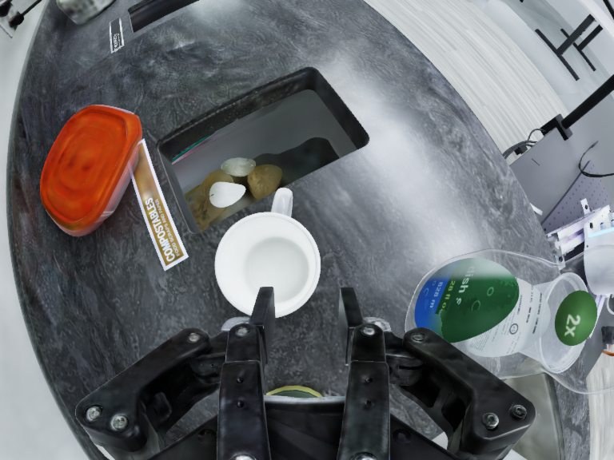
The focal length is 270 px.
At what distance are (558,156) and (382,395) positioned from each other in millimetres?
767

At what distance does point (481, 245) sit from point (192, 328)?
0.325 meters

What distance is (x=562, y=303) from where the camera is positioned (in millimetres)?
79

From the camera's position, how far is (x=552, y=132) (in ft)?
1.559

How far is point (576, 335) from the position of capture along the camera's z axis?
0.065m

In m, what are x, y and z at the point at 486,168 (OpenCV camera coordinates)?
(0.244, -0.084, 0.310)

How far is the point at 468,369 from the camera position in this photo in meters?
0.070

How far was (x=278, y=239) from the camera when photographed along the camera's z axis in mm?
276

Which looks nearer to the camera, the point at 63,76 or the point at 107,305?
the point at 107,305

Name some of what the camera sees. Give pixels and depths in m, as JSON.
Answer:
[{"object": "food container", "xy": [134, 157], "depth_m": 0.258}]

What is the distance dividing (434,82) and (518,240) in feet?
0.841

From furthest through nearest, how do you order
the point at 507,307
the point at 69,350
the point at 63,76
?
1. the point at 63,76
2. the point at 69,350
3. the point at 507,307

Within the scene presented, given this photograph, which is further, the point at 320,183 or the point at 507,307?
the point at 320,183

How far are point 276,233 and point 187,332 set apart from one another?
0.170 m

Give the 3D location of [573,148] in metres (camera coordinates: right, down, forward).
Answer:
(0.734, -0.226, 0.472)

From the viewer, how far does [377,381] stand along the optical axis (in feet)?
0.216

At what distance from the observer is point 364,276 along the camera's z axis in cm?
28.0

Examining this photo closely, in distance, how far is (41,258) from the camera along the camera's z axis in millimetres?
214
